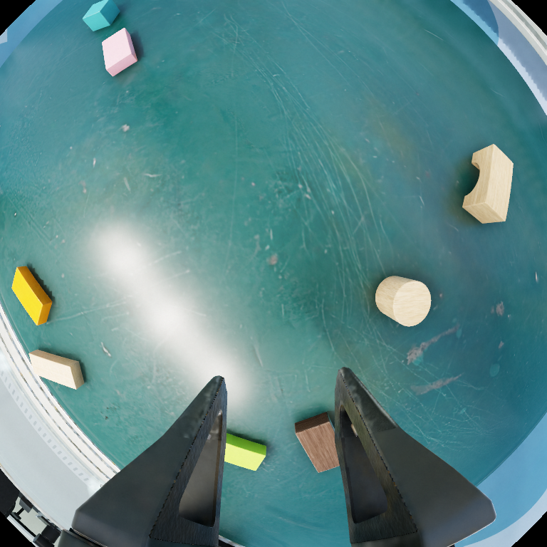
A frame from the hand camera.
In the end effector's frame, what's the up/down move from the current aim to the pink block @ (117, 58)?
Target offset 7.7 in up.
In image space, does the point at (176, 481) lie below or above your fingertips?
The point at (176, 481) appears below the fingertips in the 2D image.
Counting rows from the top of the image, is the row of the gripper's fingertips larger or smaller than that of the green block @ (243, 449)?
The row number is smaller for the gripper's fingertips.
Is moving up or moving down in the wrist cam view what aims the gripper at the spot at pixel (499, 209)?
Move the hand up.
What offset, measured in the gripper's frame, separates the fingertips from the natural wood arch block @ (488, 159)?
That's 6.7 in to the right, 4.1 in up and 3.8 in forward.
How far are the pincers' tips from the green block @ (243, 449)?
Close to 4.9 in.
